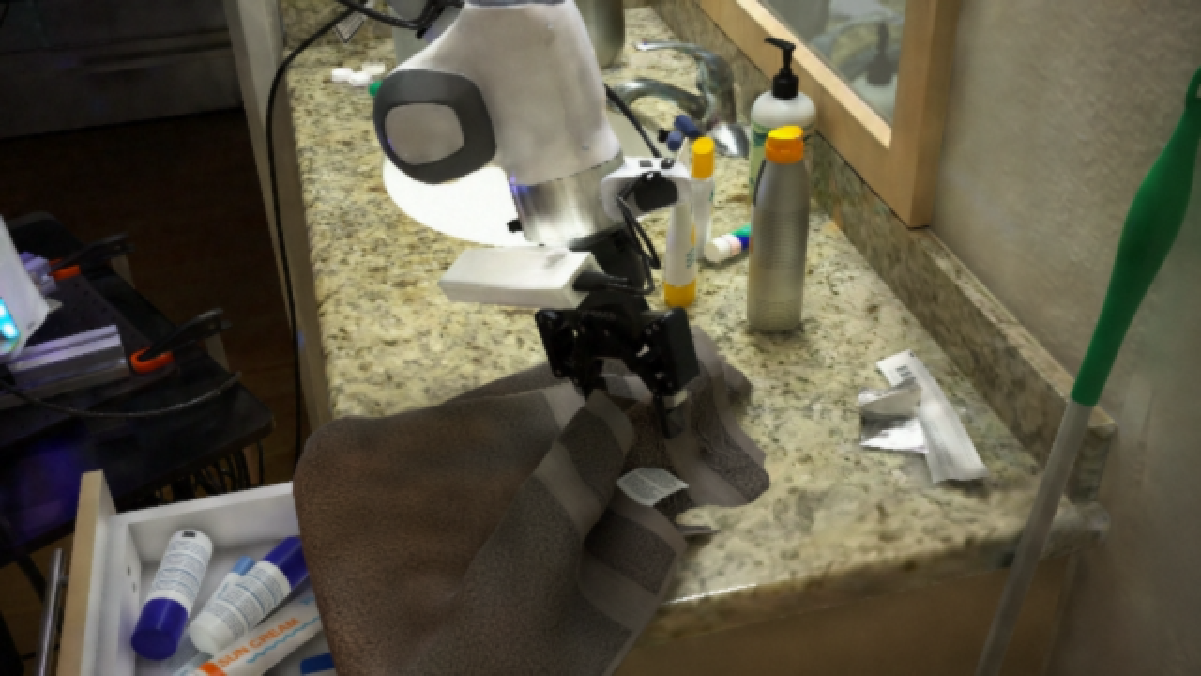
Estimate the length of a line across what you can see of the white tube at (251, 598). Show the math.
Actual size ≈ 8.8 cm
Endpoints: (197, 647), (281, 572)
Size in the image = √((281 - 197)² + (647 - 572)²) = 113 px
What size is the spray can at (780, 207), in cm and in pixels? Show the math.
Actual size ≈ 19.5 cm
Endpoints: (773, 331), (785, 126)
Size in the image = √((785 - 773)² + (331 - 126)²) = 205 px
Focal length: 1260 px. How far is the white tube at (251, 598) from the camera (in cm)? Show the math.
Depth = focal length × actual size / size in the image = 1260 × 8.8 / 113 = 98.1 cm
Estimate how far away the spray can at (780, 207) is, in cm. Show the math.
Depth = focal length × actual size / size in the image = 1260 × 19.5 / 205 = 119.9 cm
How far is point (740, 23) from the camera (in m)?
1.529
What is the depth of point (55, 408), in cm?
121.5
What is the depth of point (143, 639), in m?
1.018
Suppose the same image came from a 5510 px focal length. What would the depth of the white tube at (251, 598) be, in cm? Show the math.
Depth = focal length × actual size / size in the image = 5510 × 8.8 / 113 = 429.1 cm
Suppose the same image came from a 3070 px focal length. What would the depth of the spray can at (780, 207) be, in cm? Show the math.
Depth = focal length × actual size / size in the image = 3070 × 19.5 / 205 = 292.0 cm
